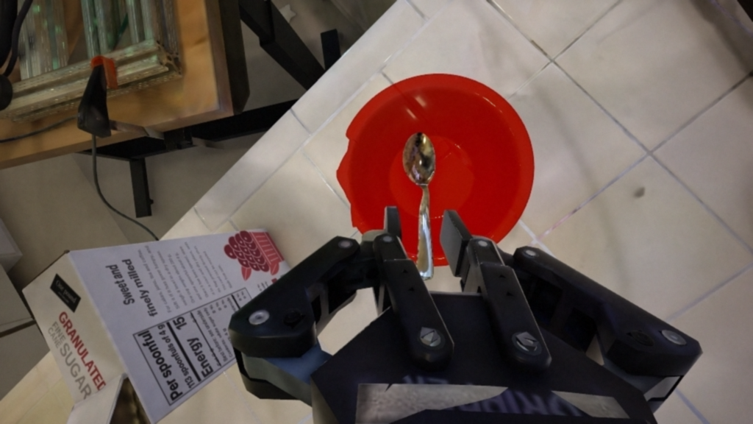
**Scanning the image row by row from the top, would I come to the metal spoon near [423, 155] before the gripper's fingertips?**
yes

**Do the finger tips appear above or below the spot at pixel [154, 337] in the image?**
above

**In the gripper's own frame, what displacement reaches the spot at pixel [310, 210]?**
left by 9.3 cm; down by 4.4 cm; forward by 11.2 cm

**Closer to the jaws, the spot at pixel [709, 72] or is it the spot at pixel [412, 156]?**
spot at pixel [412, 156]

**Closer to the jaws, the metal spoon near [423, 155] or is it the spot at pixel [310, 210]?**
metal spoon near [423, 155]

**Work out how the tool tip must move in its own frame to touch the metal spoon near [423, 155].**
right by 1.8 cm; up by 1.4 cm; forward by 10.6 cm

